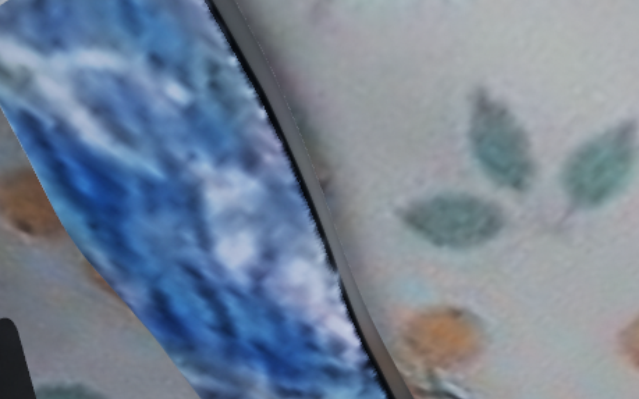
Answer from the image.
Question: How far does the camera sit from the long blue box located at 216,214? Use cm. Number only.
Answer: 17.0

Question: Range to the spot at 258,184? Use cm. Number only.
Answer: 16.6

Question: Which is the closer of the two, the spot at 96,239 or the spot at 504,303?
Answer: spot at 96,239

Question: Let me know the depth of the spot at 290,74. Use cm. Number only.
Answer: 17.6

